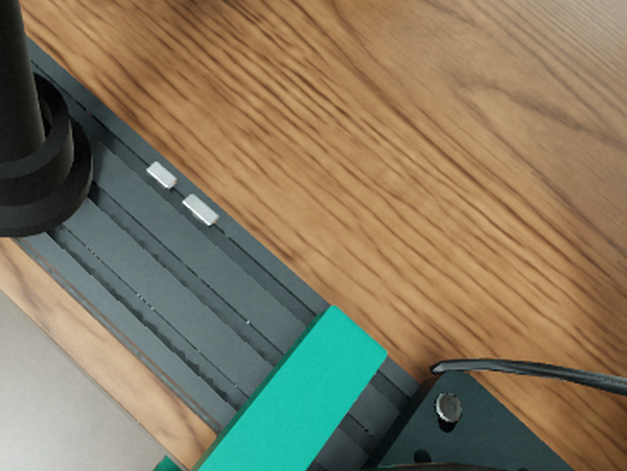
distance from the surface at 206,40 to the surface at 115,256 (centimetres) = 13.2
farther item, the surface at 258,36 vs the surface at 306,447 = surface at 258,36
line length the surface at 325,258 to the surface at 153,186 (centimetres) = 8.0
camera-to-surface at 153,186 distance (centimetres) = 19.1
distance from camera to the surface at 325,258 (centimetres) = 22.4
which farther the surface at 351,281 vs the surface at 115,256 = surface at 351,281
